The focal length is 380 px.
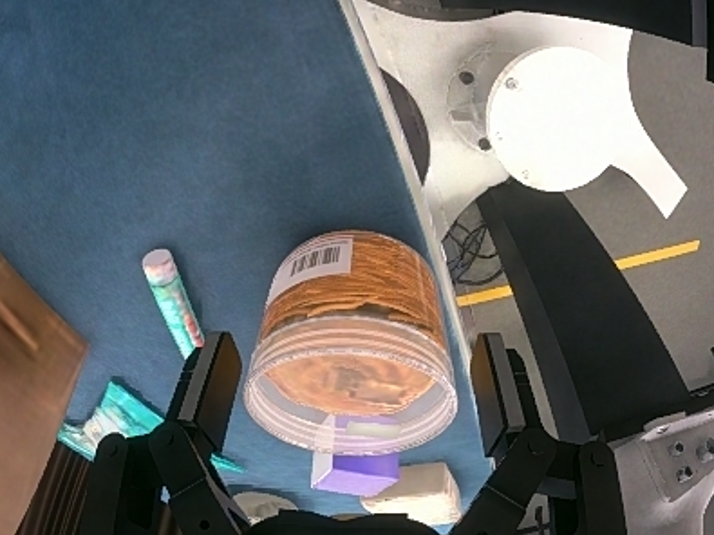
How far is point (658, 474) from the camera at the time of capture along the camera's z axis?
243mm

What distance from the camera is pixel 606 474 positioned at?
0.238 feet

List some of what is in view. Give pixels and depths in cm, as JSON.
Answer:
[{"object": "jar", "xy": [308, 290], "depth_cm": 13.4}]

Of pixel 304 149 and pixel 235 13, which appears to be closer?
pixel 235 13

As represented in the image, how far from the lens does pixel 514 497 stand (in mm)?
72

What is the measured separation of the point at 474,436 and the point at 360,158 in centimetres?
25.9

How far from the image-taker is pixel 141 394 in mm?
273

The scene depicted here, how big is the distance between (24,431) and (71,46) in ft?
0.73

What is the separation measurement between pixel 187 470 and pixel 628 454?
40.6 centimetres

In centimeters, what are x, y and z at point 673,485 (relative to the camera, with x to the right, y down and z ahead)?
(31.3, 21.1, 23.1)

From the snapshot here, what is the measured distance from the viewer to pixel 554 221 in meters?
0.58

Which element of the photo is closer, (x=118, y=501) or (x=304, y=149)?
(x=118, y=501)

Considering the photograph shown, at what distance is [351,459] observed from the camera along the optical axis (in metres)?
0.23

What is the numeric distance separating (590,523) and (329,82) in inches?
6.16

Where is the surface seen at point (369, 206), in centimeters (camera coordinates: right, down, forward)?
(0.5, -2.5, 15.7)

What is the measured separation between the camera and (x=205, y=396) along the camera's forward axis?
101 mm

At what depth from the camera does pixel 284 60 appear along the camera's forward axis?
11.9cm

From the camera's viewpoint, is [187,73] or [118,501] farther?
[187,73]
